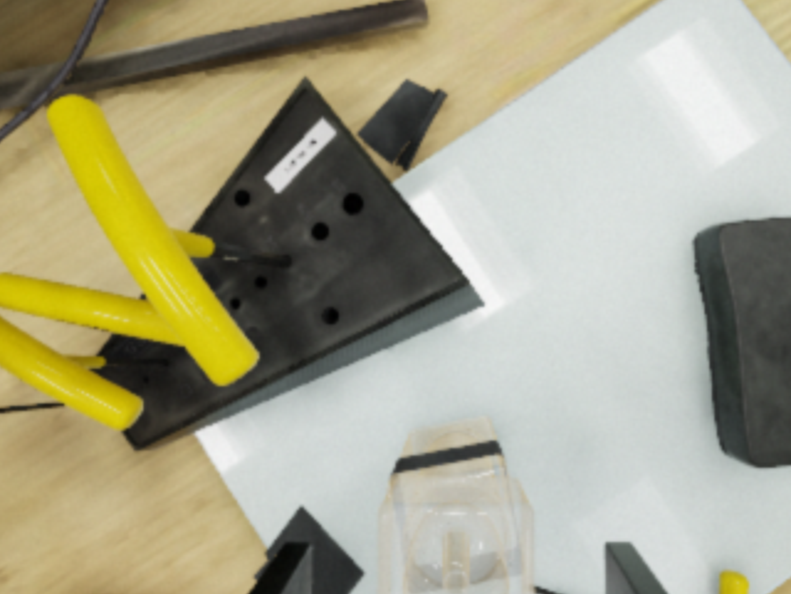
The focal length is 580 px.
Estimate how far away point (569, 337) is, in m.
0.32
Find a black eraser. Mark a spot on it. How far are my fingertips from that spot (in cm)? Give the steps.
Where the fingertips would meet: pixel (458, 568), depth ≈ 16.3 cm
Black eraser: pixel (760, 360), depth ≈ 29.2 cm
Forward = object depth − fingertip depth = 29.2 − 16.3 = 12.9 cm
Right of the fingertips ≈ 15.3 cm
Down from the fingertips ≈ -3.7 cm
Straight-line distance = √(forward² + right² + down²) = √(12.9² + 15.3² + (-3.7)²) = 20.4 cm
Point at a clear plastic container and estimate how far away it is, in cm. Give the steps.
Position in the image: (456, 493)
Opposite edges: (378, 544), (533, 544)
Apparent span = 533 − 378 = 155 px
Actual span ≈ 4.5 cm
Depth = focal length × actual span ÷ apparent span = 580 × 4.5 ÷ 155 = 16.8 cm
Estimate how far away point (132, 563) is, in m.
0.32
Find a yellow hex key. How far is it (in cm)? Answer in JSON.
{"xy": [75, 124], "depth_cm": 17.4}
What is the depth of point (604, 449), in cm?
31.6
